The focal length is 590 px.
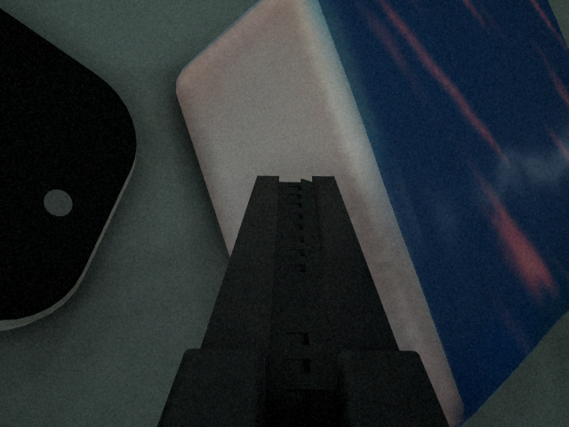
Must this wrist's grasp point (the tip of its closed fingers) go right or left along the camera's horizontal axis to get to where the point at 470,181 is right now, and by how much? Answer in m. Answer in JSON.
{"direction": "right", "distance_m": 0.041}

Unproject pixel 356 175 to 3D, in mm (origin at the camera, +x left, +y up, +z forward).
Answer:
(-15, 8, 119)

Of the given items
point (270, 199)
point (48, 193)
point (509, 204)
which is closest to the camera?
point (270, 199)

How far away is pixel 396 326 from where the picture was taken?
0.389 ft

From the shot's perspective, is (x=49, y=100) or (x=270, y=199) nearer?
(x=270, y=199)

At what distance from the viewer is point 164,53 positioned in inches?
6.43

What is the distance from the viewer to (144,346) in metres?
0.136

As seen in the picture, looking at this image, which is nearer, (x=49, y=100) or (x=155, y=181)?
(x=49, y=100)

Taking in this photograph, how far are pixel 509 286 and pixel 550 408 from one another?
0.438ft

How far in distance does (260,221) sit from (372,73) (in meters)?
0.060

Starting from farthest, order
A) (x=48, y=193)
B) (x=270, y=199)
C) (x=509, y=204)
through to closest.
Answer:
(x=509, y=204) > (x=48, y=193) > (x=270, y=199)

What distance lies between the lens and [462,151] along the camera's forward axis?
0.458ft

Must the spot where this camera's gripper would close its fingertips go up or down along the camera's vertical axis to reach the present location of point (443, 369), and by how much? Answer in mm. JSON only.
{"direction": "down", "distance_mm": 30}

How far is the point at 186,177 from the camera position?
15.6 cm

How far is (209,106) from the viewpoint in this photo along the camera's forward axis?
14.8cm

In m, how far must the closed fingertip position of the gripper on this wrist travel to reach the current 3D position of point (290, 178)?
0.036

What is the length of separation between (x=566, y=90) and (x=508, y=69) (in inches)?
1.50

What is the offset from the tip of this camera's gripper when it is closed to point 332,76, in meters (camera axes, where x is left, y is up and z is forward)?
(-0.008, 0.028, 0.023)

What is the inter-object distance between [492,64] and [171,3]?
9.2 cm

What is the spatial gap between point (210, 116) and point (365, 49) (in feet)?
0.143

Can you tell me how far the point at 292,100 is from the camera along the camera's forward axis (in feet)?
0.418

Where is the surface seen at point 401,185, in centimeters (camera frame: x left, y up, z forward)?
(-2.4, 0.6, 12.0)

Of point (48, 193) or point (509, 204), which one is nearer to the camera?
point (48, 193)

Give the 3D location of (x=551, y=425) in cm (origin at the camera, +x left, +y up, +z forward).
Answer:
(-10.6, -8.4, 23.7)

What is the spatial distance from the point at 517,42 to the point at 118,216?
0.415 ft

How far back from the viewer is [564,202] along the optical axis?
16.8 cm

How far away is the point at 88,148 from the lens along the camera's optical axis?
12.5 centimetres
